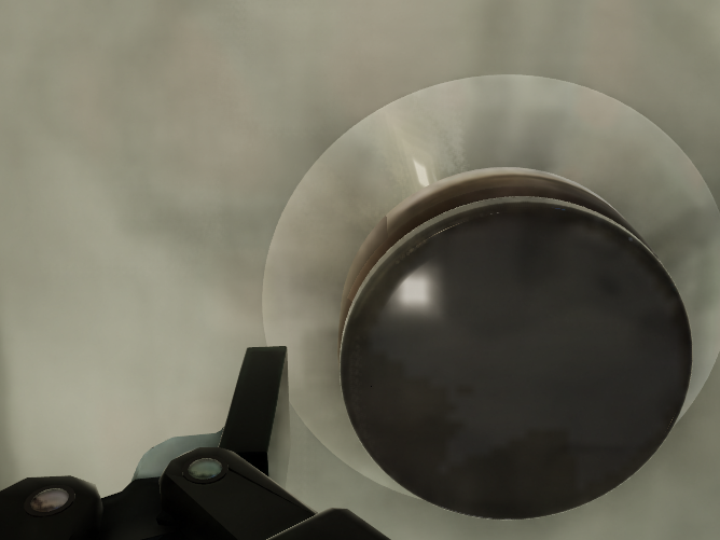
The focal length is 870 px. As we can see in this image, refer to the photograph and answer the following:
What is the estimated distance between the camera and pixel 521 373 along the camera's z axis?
164mm

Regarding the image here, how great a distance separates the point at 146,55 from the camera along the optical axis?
0.175m

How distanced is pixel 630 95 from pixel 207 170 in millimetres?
89

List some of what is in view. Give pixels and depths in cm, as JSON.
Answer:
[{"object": "burner cap", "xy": [458, 336], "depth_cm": 16.2}]

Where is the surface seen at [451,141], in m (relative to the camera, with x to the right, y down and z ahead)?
(0.019, -0.026, 0.177)

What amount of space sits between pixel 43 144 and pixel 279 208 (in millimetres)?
51

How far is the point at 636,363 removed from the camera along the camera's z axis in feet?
0.537

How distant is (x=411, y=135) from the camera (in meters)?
0.178

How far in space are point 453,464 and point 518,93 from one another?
0.075 meters

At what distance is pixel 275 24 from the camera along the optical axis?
173 mm

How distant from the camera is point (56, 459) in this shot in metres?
0.208

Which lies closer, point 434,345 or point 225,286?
point 434,345

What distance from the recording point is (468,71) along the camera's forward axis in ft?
0.578

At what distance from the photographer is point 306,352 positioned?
19.5 centimetres

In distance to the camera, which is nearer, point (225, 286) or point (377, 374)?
point (377, 374)

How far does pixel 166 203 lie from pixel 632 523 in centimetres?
13.4

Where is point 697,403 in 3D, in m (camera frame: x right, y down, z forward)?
(0.078, 0.031, 0.201)
